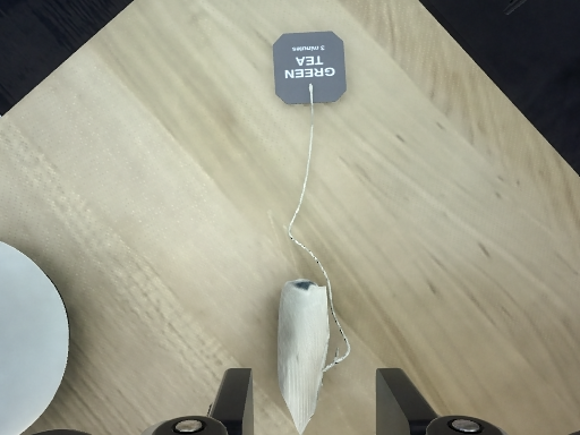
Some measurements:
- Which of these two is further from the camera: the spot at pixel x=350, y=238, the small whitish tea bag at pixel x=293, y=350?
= spot at pixel x=350, y=238
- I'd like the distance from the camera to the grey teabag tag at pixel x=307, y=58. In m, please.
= 0.187
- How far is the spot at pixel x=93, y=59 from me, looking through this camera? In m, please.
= 0.187
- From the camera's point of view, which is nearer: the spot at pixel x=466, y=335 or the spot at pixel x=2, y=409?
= spot at pixel x=2, y=409
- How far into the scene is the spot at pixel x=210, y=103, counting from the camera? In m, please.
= 0.188
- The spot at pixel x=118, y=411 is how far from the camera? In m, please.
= 0.185
